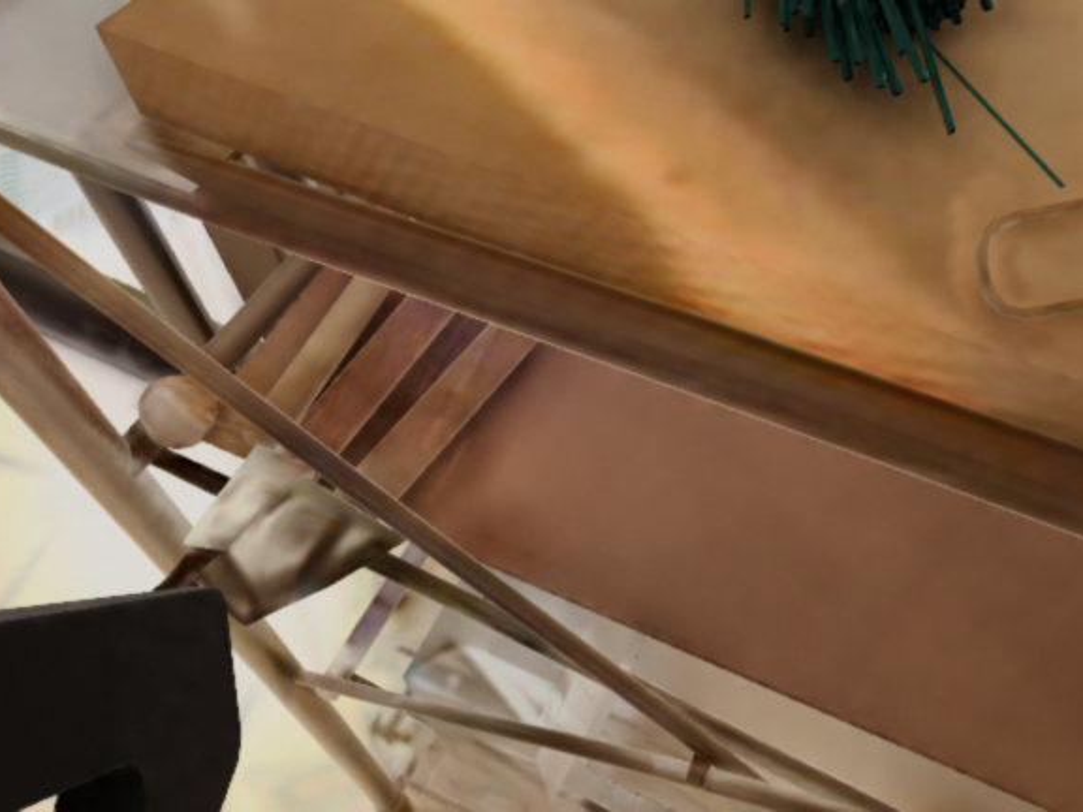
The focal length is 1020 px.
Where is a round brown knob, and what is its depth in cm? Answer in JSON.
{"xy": [181, 414], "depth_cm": 45.3}
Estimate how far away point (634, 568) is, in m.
0.422
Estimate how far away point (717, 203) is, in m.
0.139
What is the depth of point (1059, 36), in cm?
15.9
